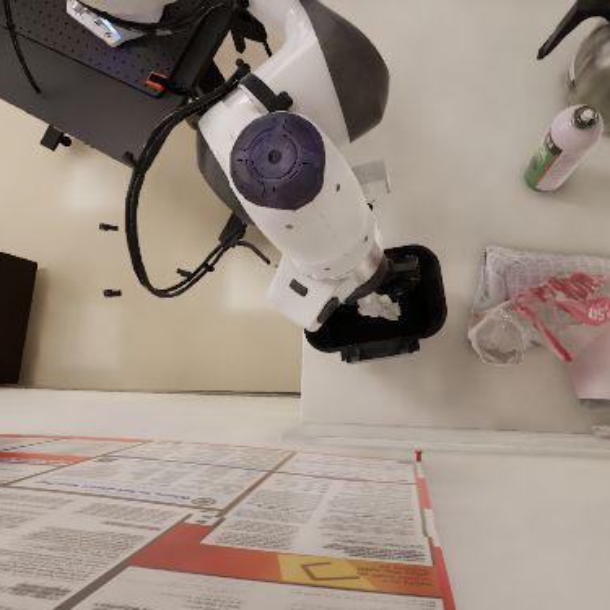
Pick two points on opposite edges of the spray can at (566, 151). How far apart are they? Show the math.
True size ≈ 6.2 cm
Edge pixels: (545, 133), (578, 162)
Size in the image = √((578 − 545)² + (162 − 133)²) = 44 px
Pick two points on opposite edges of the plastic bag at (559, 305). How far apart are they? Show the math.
True size ≈ 10.4 cm
Edge pixels: (546, 280), (581, 349)
Size in the image = √((581 − 546)² + (349 − 280)²) = 77 px
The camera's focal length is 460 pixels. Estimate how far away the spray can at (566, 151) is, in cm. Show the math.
Distance = focal length × true size ÷ size in the image = 460 × 6.2 ÷ 44 = 64.8 cm
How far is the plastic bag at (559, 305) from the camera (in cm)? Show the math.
Distance = focal length × true size ÷ size in the image = 460 × 10.4 ÷ 77 = 62.1 cm
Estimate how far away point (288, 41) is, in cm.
37.7
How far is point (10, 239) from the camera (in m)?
1.904
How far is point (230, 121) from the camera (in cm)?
35.8
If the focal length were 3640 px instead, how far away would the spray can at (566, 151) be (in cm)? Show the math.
Distance = focal length × true size ÷ size in the image = 3640 × 6.2 ÷ 44 = 512.9 cm
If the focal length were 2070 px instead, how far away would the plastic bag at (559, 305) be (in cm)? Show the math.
Distance = focal length × true size ÷ size in the image = 2070 × 10.4 ÷ 77 = 279.6 cm
